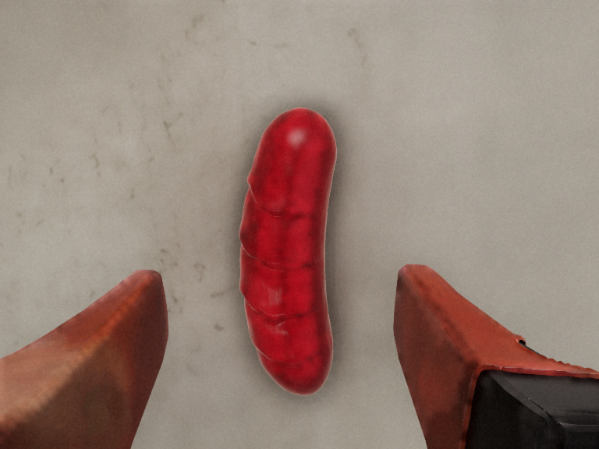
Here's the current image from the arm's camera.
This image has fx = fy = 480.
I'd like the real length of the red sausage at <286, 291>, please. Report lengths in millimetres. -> 90 millimeters
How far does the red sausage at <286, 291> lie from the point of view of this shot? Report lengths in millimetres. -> 148 millimeters
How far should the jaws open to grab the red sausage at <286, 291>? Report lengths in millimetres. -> 28 millimeters
